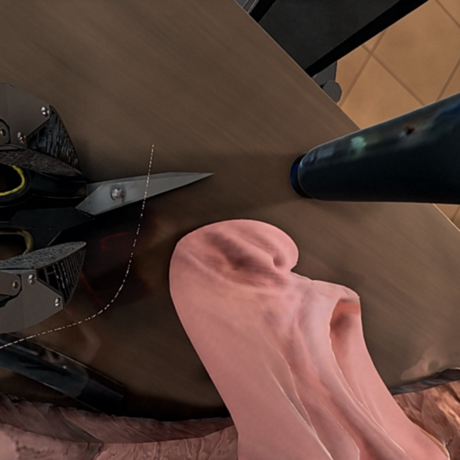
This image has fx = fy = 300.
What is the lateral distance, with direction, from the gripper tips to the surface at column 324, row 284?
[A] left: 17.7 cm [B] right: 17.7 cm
B
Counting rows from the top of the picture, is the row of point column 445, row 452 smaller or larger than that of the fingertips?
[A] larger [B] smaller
A
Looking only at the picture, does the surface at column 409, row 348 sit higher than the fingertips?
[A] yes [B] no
B
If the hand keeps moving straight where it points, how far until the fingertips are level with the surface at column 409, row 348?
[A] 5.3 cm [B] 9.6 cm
B
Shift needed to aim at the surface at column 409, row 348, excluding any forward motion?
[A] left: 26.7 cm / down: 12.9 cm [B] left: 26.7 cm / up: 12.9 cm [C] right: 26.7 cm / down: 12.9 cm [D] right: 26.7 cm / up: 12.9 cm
C
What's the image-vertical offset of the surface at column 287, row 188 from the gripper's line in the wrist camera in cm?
Up: 1.6 cm
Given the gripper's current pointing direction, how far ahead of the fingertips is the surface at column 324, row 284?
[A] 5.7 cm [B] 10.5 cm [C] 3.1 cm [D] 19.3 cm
A
